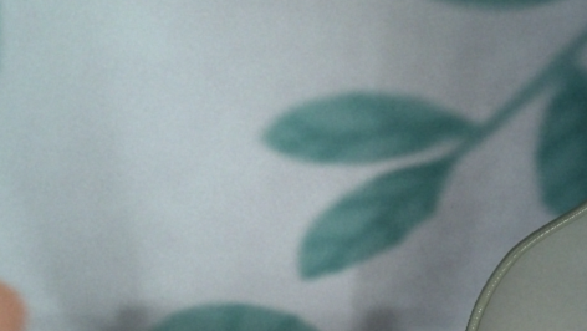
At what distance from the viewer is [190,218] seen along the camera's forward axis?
0.367 feet

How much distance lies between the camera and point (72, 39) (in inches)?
3.66

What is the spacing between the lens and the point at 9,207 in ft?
0.36

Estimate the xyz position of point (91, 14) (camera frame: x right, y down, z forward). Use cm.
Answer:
(-2.0, -1.5, 9.1)

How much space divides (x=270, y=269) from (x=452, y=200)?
26 millimetres

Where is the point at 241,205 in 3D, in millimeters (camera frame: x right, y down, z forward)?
(-6, 5, 110)

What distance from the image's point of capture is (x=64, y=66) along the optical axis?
0.10 m

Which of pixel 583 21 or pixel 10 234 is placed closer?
pixel 583 21

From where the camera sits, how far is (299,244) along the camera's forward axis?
11.5 cm

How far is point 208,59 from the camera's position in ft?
0.31

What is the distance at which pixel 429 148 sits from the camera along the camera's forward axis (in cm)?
10.4

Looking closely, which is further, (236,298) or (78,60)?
(236,298)

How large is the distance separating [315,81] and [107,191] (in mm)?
30

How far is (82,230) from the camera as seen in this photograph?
11.3cm

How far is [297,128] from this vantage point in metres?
0.10

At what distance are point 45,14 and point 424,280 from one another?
0.06m

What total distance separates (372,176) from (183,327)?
0.127 ft

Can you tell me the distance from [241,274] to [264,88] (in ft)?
0.10

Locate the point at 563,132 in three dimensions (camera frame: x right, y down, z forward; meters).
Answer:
(0.031, -0.004, 0.103)

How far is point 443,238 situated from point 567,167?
1.8cm

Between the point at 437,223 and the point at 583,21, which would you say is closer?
the point at 583,21
